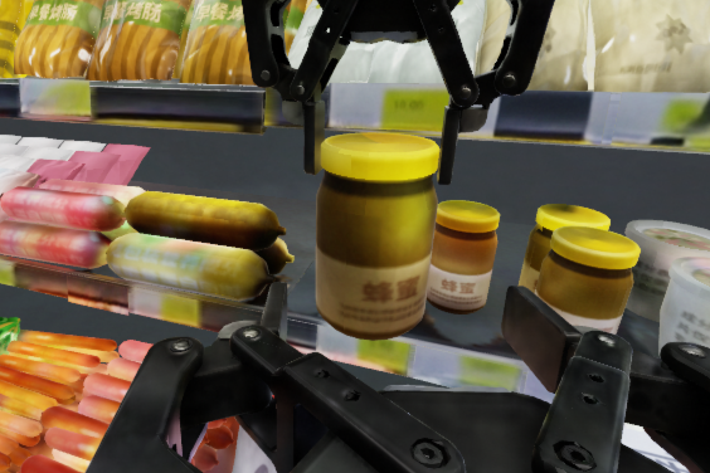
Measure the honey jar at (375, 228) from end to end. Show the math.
Physical size ~ 11.7 cm
Edge pixels: (373, 340), (378, 133)
Size in the image = sqrt((378 - 373)**2 + (340 - 133)**2) = 207 px
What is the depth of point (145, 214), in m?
0.460
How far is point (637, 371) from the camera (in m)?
0.106
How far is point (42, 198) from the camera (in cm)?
51.2
